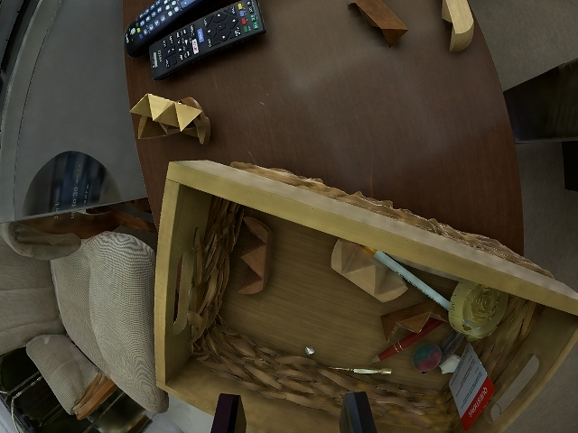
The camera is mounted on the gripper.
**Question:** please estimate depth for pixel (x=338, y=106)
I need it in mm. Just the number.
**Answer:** 226

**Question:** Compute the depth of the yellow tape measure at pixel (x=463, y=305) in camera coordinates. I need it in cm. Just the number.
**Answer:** 19.0

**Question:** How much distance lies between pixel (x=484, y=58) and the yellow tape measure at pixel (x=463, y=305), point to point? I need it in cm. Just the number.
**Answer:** 22.8

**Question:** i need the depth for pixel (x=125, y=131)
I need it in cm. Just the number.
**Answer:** 45.2

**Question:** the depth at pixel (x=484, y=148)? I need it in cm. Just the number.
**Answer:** 20.1

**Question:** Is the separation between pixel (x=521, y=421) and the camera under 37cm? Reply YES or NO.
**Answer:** NO

